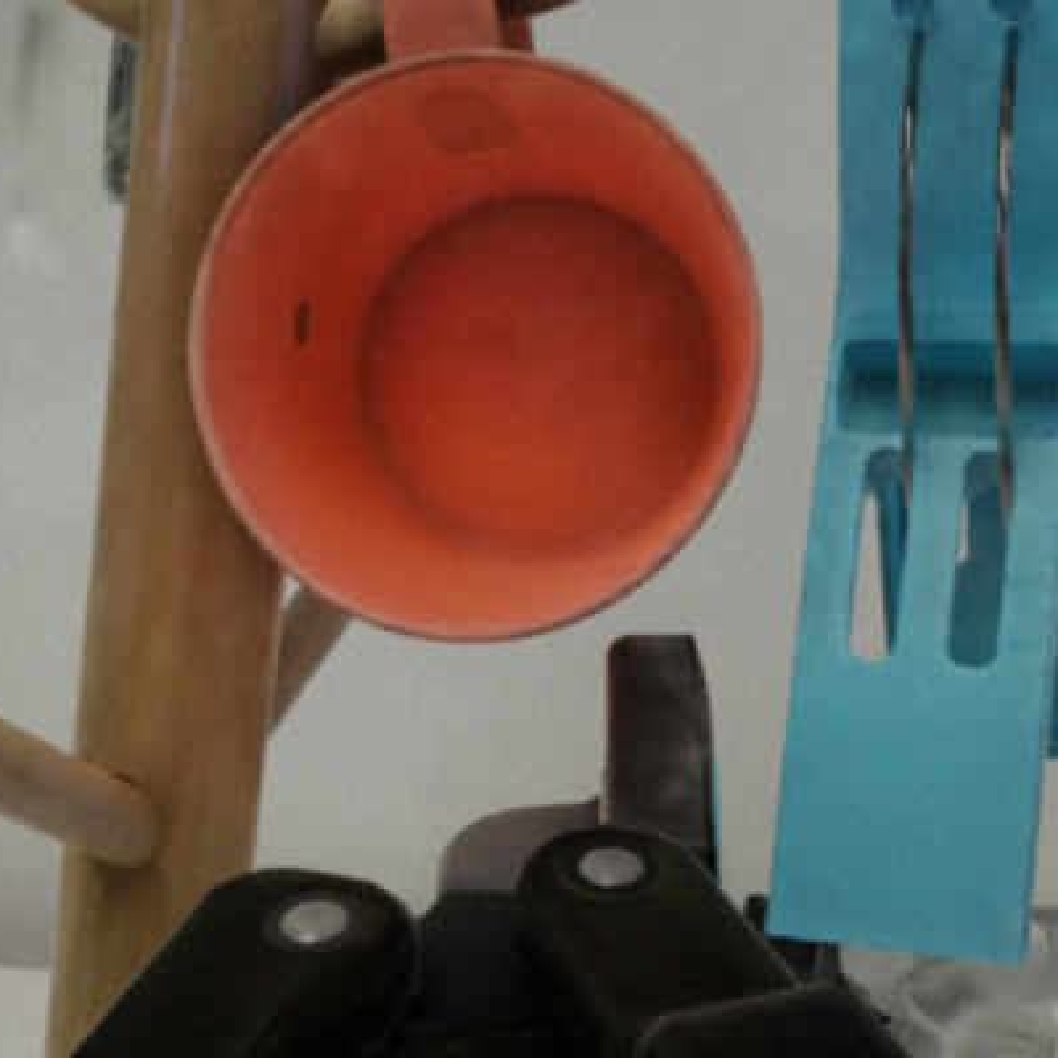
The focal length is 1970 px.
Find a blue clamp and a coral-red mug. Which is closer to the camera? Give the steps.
Blue clamp: at (1001, 384), depth ≈ 17.0 cm
Coral-red mug: at (482, 263), depth ≈ 23.3 cm
Compare the depths: 17.0 < 23.3
Closer: blue clamp
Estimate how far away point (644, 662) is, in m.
0.158
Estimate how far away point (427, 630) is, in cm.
19.3
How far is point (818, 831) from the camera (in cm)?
17.0
